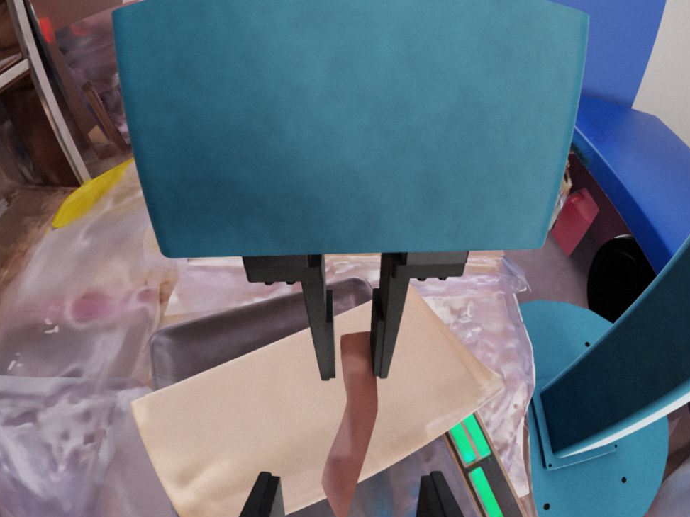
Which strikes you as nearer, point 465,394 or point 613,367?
point 465,394

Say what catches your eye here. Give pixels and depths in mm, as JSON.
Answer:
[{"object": "reddish-brown strip", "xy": [365, 406], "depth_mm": 158}]

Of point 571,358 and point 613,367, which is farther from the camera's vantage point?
point 571,358

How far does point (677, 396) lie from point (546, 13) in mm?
421

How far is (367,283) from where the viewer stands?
354 mm

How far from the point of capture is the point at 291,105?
85mm

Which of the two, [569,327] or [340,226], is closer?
[340,226]

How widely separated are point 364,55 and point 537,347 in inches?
28.13

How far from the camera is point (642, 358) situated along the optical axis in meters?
0.310

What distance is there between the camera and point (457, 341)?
0.879ft

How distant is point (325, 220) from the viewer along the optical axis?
0.105 m

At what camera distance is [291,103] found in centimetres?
8.5

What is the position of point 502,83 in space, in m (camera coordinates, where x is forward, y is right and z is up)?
(0.082, 0.043, 0.048)

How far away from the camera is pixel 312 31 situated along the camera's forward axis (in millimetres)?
74

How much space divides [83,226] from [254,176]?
640 mm

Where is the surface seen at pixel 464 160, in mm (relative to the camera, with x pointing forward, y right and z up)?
(95, 34, 28)

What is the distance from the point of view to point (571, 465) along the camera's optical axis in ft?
1.531

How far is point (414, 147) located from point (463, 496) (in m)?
0.267
